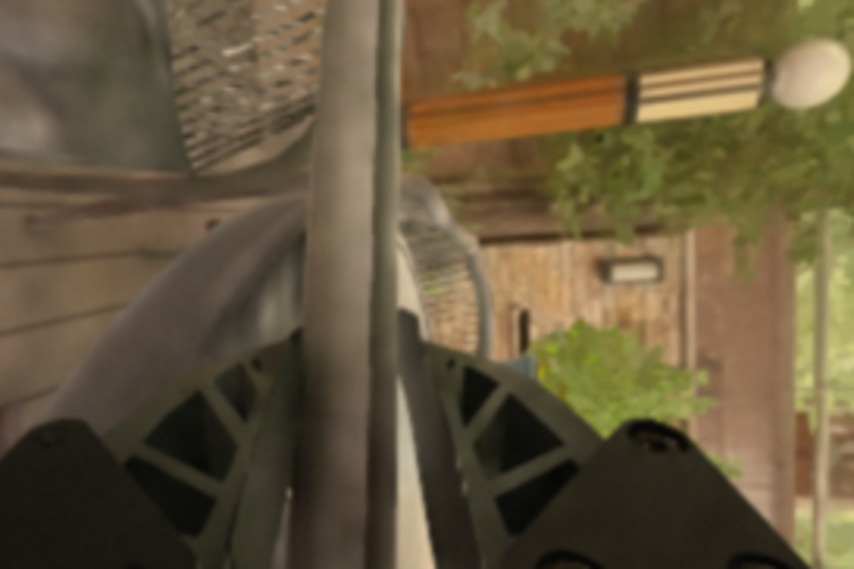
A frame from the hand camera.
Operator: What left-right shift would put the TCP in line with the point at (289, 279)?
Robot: 0.026 m left
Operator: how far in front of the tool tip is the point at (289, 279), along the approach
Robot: 0.097 m
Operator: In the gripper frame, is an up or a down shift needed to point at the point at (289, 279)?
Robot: down
